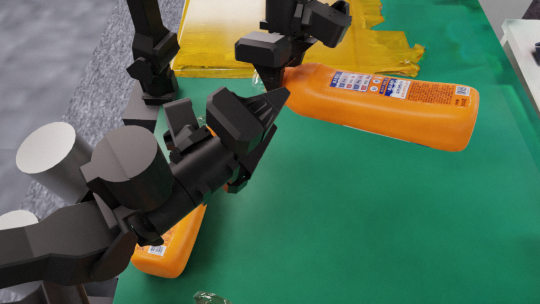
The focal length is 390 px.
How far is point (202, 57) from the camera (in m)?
0.92
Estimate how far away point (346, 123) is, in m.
0.51
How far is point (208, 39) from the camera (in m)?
0.96
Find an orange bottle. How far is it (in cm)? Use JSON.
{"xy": [379, 102], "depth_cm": 47.8}
